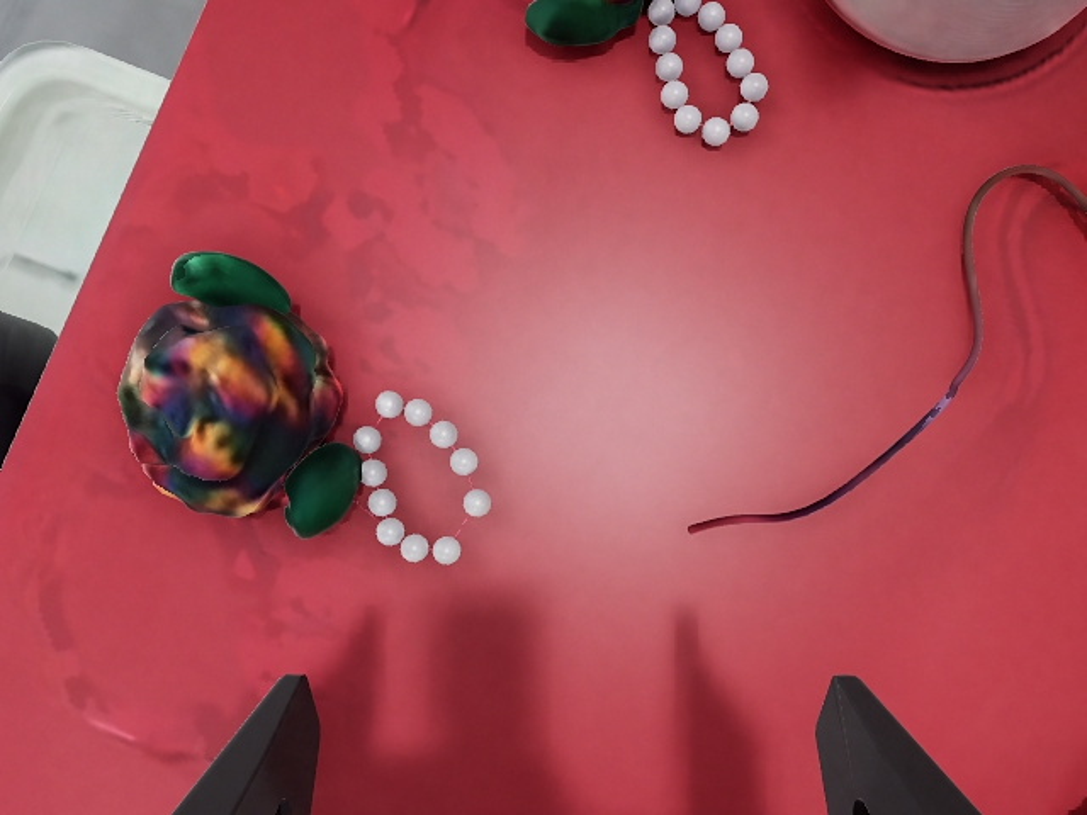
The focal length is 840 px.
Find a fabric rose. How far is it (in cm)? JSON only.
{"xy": [208, 442], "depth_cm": 18.5}
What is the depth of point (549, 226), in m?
0.22
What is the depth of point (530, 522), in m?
0.21
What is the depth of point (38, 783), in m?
0.21
